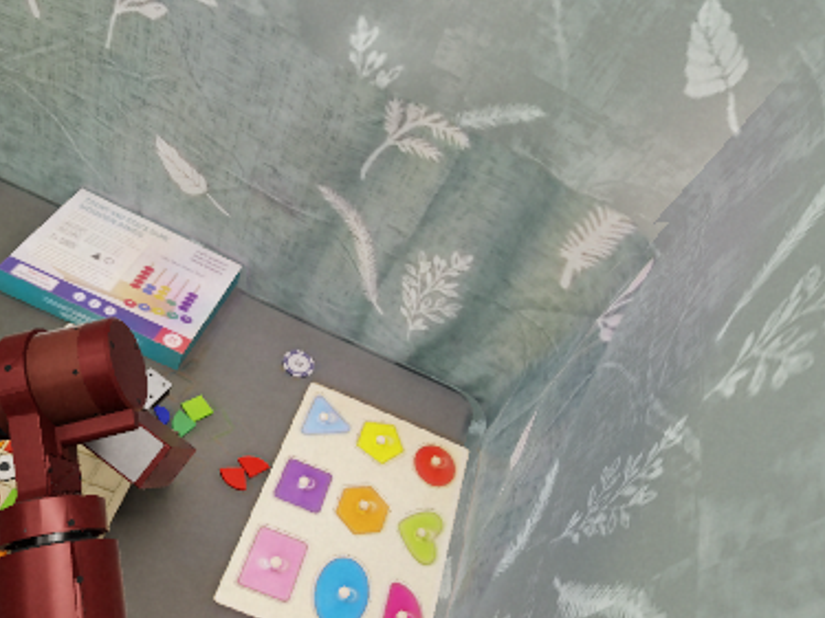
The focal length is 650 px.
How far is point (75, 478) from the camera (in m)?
0.39
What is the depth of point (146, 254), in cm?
78.8
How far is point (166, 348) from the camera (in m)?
0.73
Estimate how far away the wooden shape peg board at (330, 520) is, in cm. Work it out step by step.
Real span ≈ 22.2 cm
Edges: (262, 491), (444, 569)
Apparent span = √((444 - 262)² + (569 - 491)²) = 198 px
Depth = focal length × real span / apparent span = 650 × 22.2 / 198 = 72.9 cm
